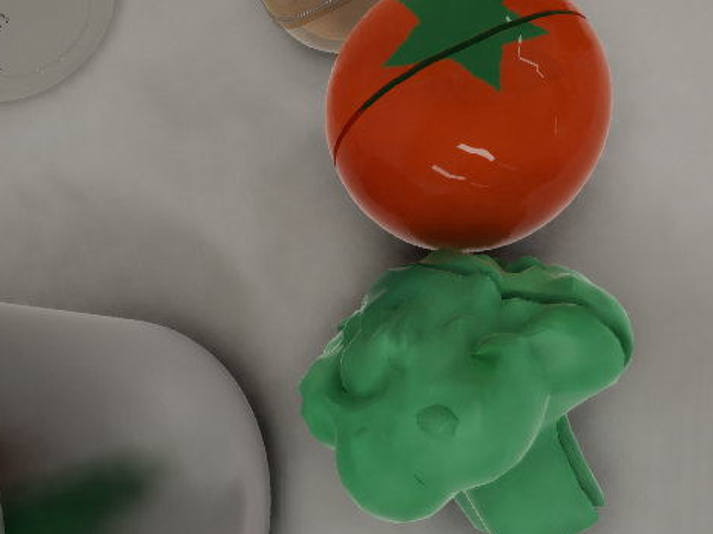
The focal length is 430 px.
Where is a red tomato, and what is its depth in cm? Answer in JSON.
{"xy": [500, 115], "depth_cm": 7.4}
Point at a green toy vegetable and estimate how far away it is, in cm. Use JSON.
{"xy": [440, 349], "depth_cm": 6.0}
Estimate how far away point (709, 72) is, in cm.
11.7
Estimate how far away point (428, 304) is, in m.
0.066
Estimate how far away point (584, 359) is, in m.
0.061
